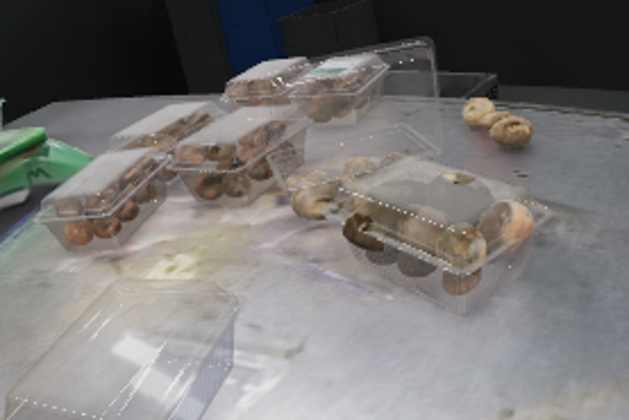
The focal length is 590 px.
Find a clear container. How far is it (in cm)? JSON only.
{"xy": [382, 119], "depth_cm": 49.6}
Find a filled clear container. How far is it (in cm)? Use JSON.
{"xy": [425, 212], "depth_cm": 41.1}
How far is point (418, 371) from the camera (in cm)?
38.2
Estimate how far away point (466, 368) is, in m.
0.372
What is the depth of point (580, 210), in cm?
50.6
